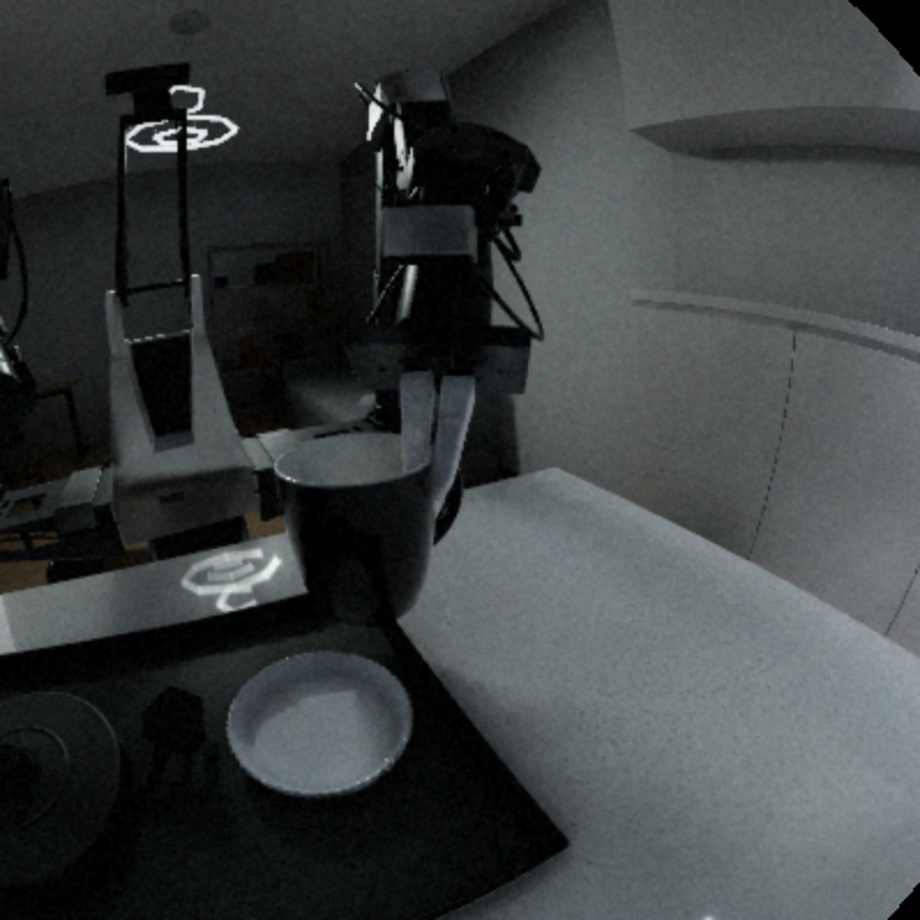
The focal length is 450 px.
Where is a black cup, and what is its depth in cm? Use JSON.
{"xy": [376, 549], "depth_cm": 22.4}
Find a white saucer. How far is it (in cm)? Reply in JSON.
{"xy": [358, 713], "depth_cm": 23.1}
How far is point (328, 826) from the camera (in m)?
0.17
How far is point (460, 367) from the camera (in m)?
0.25
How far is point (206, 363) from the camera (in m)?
0.48
